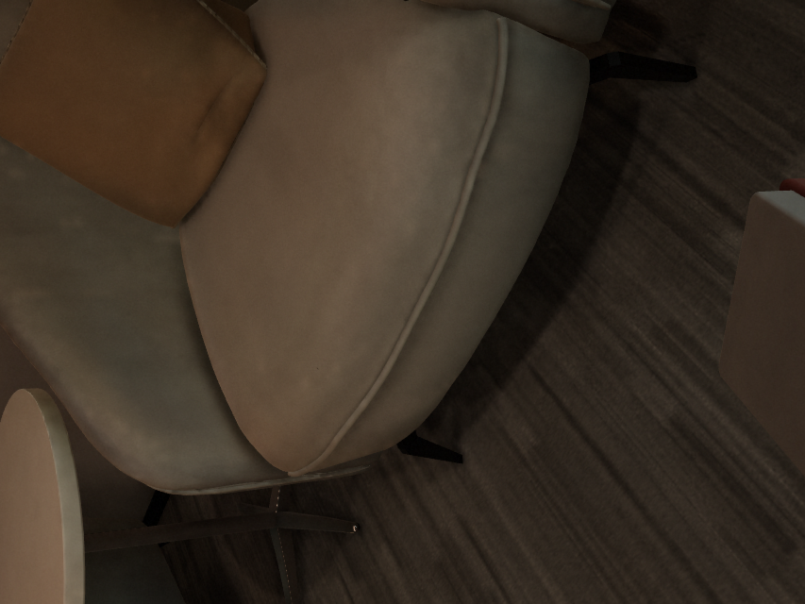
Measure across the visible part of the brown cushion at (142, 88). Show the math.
Real size ≈ 34.0 cm
Opposite edges: (20, 21), (236, 139)
Size in pixels = sqrt((236 - 20)^2 + (139 - 21)^2) = 246 px
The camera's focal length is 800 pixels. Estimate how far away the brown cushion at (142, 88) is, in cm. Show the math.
Distance = focal length * real size / size in pixels = 800 * 34.0 / 246 = 110.6 cm
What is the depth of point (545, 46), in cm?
88.3
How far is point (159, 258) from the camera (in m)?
1.418
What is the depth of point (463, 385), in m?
1.349
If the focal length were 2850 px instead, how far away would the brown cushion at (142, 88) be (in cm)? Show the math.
Distance = focal length * real size / size in pixels = 2850 * 34.0 / 246 = 393.9 cm
